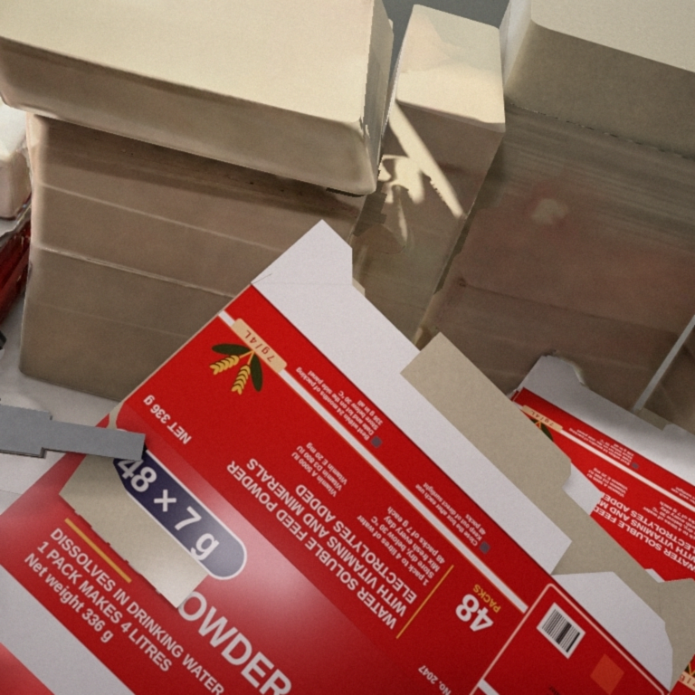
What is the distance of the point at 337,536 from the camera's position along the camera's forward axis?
0.402m

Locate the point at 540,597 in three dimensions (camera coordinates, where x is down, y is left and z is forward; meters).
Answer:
(0.136, -0.105, 0.423)

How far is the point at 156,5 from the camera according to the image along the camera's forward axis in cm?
50.5

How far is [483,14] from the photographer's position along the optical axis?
1575 millimetres

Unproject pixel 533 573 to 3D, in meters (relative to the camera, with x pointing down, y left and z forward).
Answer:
(0.123, -0.102, 0.425)

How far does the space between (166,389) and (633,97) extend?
40.3 centimetres

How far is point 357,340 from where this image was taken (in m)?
0.433

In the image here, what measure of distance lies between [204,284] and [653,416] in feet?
1.317

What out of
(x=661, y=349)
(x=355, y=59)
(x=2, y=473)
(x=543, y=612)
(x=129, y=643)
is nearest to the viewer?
(x=129, y=643)

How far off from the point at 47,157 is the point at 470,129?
0.287 metres

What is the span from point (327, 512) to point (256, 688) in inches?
3.55

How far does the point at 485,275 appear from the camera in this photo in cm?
67.2

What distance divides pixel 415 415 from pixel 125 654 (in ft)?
0.621

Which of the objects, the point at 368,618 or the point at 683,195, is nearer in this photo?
the point at 368,618

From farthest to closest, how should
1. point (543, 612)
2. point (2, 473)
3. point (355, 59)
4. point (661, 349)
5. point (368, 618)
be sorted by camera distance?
point (661, 349), point (2, 473), point (355, 59), point (543, 612), point (368, 618)

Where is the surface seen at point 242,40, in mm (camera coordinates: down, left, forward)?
(-197, 67, 500)

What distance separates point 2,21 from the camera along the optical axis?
436 mm

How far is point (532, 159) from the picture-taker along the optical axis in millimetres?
607

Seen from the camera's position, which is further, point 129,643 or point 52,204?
point 52,204

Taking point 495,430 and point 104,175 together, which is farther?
point 104,175

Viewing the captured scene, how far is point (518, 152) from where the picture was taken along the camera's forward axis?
0.606 meters

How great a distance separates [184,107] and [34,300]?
23.2 cm

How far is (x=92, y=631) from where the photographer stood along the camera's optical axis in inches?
14.41
